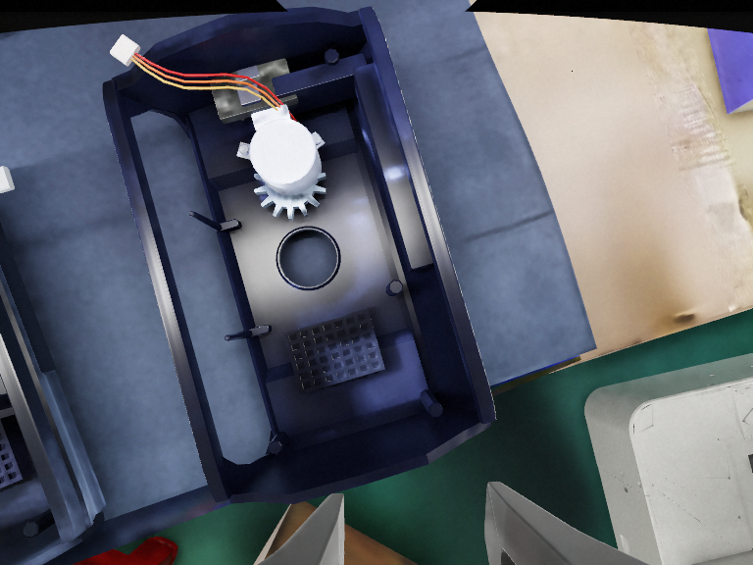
In the gripper's forward direction, the gap from the tips to pixel <376, 445> measures 3.8 inches.
In the gripper's forward direction, the gap from the tips to pixel <183, 50> measures 4.8 inches.
In the gripper's forward direction, the gap from the tips to pixel <26, 111> measures 7.3 inches.
The TCP must translate sideways to align with pixel <26, 111>, by 7.5 inches left.
